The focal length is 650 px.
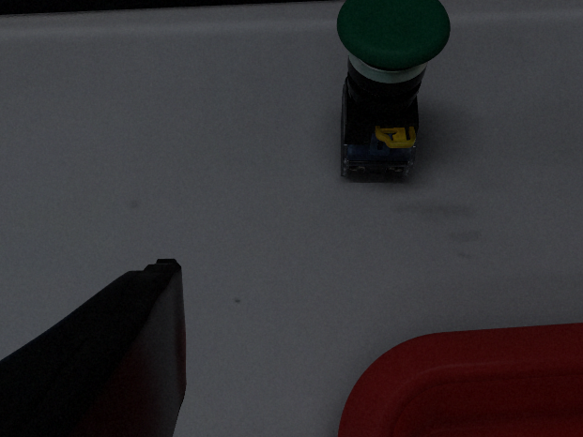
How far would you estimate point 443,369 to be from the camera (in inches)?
7.80

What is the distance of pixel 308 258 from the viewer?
253 millimetres

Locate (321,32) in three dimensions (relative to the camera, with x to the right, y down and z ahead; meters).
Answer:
(0.014, -0.090, 0.313)

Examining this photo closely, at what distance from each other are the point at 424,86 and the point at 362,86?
0.253ft

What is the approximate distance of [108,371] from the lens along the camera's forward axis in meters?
0.067

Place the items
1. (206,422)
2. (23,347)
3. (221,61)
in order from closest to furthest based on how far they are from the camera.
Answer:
1. (23,347)
2. (206,422)
3. (221,61)

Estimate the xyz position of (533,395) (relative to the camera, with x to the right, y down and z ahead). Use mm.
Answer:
(78, 57, 208)

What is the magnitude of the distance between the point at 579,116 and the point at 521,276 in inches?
3.35

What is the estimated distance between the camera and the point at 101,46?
31.1 cm

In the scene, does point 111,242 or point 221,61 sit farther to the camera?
point 221,61

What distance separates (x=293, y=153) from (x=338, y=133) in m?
0.022

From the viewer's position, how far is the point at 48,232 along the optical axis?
261 millimetres

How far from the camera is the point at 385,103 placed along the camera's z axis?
0.231 m

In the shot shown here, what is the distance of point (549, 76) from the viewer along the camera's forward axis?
0.969 ft

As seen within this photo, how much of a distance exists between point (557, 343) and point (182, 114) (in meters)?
0.180

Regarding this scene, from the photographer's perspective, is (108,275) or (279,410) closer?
(279,410)

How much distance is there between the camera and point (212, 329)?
0.239 m

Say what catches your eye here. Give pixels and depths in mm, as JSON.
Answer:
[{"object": "green button", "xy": [368, 119], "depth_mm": 239}]
